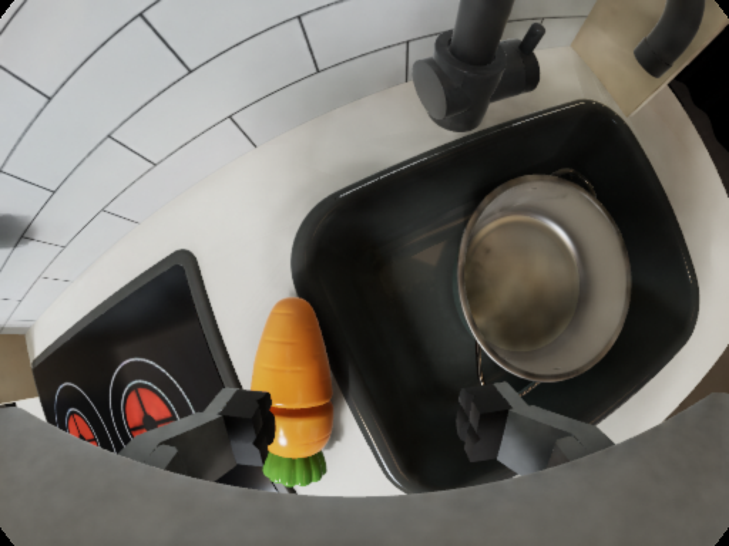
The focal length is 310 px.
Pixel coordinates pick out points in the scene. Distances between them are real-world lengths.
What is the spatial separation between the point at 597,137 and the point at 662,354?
15.4 cm

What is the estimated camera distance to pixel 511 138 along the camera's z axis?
0.149m

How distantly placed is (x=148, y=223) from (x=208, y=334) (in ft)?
0.295

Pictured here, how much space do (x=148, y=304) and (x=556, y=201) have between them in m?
0.271

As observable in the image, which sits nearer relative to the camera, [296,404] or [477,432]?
[477,432]

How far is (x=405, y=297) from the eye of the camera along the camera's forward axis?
20.7cm

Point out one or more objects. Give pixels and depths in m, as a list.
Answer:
- carrot [299, 356]: 0.116 m
- silver metal pot [537, 310]: 0.194 m
- tap lever [524, 47]: 0.107 m

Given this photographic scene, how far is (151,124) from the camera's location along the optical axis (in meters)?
0.105

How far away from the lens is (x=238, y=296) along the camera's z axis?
0.155 m

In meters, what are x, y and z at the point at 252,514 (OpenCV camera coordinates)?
(-0.015, 0.032, 0.030)

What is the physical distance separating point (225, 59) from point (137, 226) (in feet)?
0.444

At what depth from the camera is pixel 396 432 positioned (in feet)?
0.476

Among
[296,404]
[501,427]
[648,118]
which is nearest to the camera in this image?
[501,427]

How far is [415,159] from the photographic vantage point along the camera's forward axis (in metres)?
0.148

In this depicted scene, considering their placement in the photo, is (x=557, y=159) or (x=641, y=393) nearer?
(x=641, y=393)

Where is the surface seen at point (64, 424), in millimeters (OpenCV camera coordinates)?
(-275, 139, 158)

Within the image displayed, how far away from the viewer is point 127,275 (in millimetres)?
166

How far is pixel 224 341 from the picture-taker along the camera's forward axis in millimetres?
153
